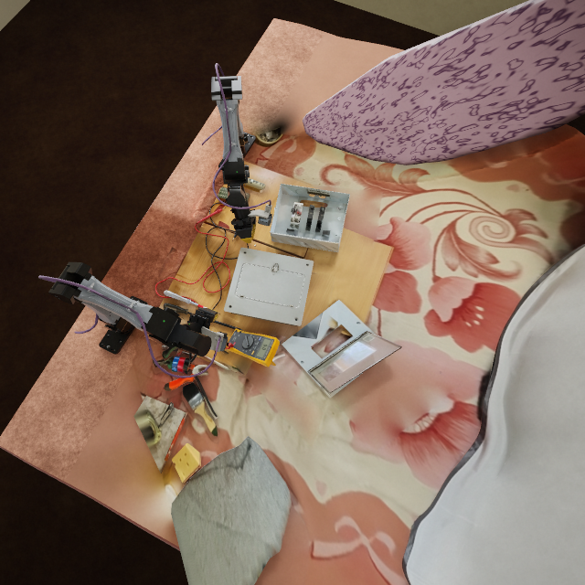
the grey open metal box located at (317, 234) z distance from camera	1.56 metres.
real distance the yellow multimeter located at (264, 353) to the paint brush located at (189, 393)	0.28 metres.
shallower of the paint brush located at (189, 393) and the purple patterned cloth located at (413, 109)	The paint brush.
